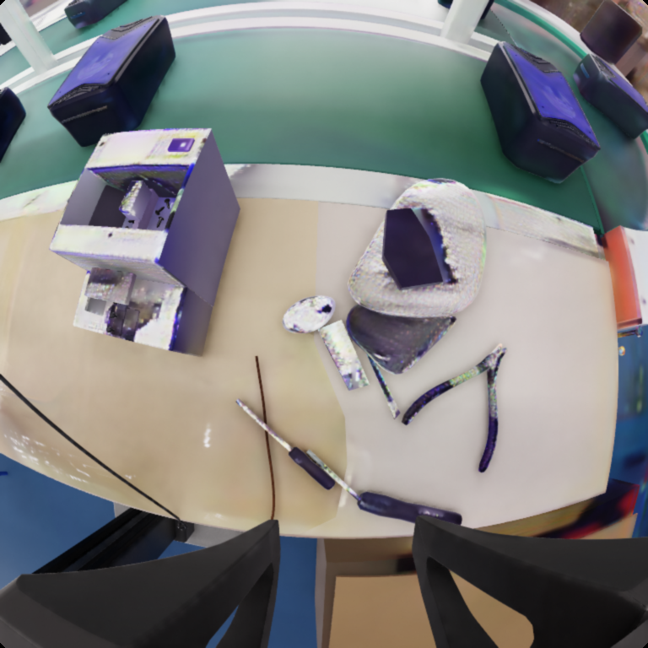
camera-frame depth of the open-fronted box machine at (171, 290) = 0.24 m
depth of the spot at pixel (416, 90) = 0.39 m
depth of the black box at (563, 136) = 0.28 m
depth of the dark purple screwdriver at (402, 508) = 0.27 m
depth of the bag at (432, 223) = 0.29 m
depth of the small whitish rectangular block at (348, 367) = 0.30 m
